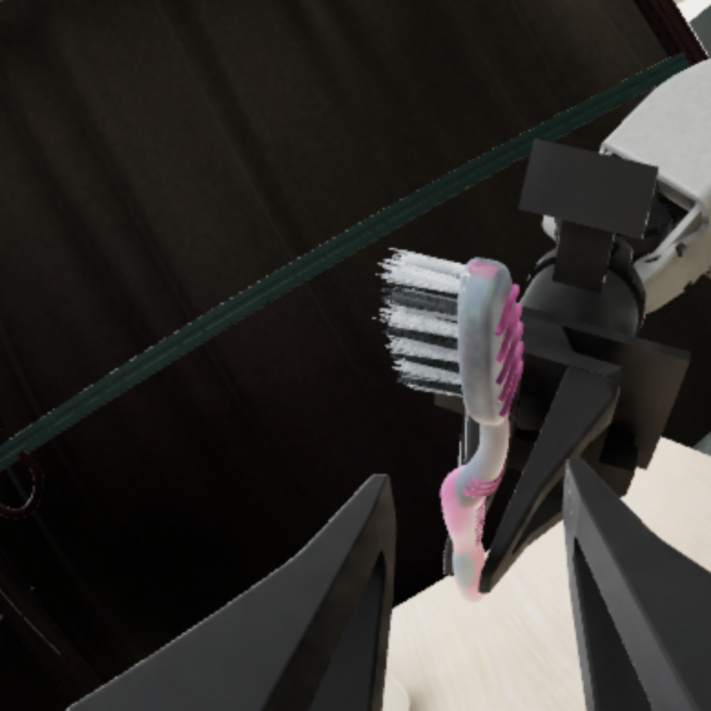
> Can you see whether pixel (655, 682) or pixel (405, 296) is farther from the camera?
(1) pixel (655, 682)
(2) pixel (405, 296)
2
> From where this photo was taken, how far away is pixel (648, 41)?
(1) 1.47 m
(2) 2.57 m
1
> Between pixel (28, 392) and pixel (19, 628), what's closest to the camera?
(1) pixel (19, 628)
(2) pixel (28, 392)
1
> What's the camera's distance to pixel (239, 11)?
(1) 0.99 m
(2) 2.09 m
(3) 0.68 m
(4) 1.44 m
4
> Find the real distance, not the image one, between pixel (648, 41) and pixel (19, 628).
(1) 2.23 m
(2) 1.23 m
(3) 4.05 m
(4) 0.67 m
1
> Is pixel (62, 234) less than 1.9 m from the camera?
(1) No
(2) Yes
2
